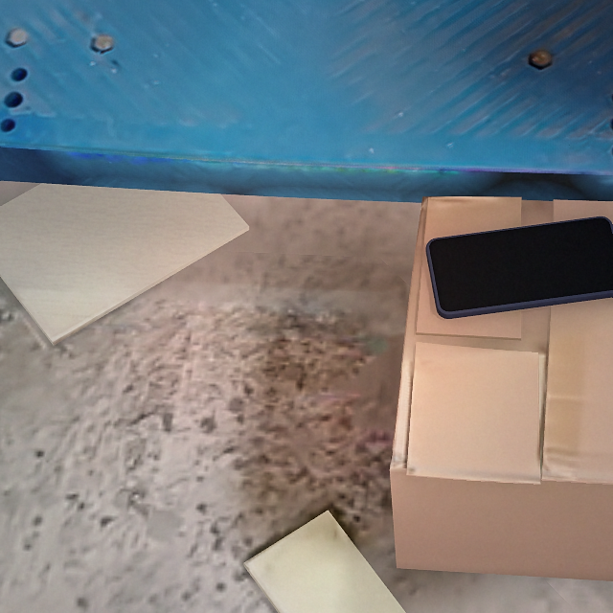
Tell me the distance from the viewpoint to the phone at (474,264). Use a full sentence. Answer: In camera coordinates, the phone at (474,264) has a depth of 1.25 m.
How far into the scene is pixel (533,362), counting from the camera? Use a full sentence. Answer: In this image, the depth of pixel (533,362) is roughly 1.22 m.
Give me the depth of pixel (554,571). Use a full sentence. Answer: Pixel (554,571) sits 1.32 m from the camera.
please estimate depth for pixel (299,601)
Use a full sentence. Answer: Seen from the camera, pixel (299,601) lies at a depth of 1.33 m.
